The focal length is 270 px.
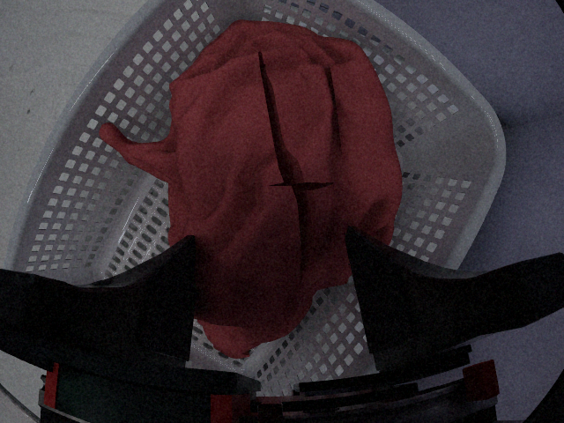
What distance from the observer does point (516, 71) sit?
0.177m

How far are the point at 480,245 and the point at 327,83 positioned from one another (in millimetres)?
272

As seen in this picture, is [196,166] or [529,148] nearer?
[196,166]

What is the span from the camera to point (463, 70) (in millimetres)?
229

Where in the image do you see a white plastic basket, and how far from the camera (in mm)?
[467, 151], 169 mm

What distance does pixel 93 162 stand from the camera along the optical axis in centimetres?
16.7

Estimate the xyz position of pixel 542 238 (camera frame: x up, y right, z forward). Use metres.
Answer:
(-0.026, 0.257, 0.181)

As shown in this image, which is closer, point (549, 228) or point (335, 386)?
point (335, 386)

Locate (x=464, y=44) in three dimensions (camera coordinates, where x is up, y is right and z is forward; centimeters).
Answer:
(16.6, 18.2, 19.2)

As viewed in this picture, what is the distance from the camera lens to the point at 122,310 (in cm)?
6.7

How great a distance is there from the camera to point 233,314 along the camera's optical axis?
0.142 metres

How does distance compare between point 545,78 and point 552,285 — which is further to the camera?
point 545,78

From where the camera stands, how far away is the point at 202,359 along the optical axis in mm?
240

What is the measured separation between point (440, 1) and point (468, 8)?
26 mm

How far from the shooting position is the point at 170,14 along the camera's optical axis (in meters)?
0.139

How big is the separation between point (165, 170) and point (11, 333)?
5.23 inches

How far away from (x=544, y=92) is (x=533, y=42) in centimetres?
7.3

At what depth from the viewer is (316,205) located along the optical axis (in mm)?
136
